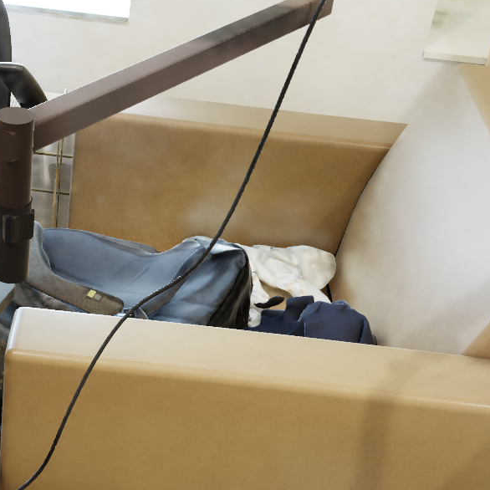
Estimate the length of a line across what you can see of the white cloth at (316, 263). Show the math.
Actual size ~ 7.7 cm
Edges: (306, 245), (328, 283)
Size in pixels = sqrt((328 - 306)**2 + (283 - 245)**2) = 44 px
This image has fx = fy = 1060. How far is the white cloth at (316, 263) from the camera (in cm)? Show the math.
Depth = focal length * actual size / size in pixels = 1060 * 7.7 / 44 = 185.5 cm
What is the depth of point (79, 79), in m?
2.03
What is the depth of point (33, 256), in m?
1.64
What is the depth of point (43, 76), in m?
2.03
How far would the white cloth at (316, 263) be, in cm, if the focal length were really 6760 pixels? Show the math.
Depth = focal length * actual size / size in pixels = 6760 * 7.7 / 44 = 1183.0 cm
